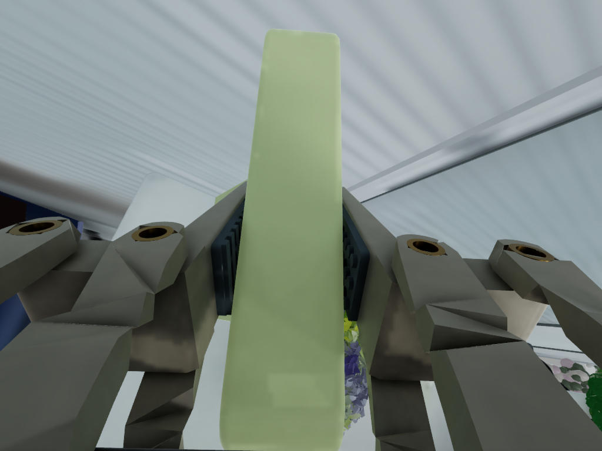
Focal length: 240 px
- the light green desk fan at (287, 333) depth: 0.054 m.
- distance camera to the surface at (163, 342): 0.042 m.
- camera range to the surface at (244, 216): 0.063 m.
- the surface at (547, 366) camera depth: 0.804 m.
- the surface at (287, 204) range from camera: 0.064 m.
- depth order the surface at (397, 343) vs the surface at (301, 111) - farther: The surface at (301, 111).
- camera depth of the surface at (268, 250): 0.060 m.
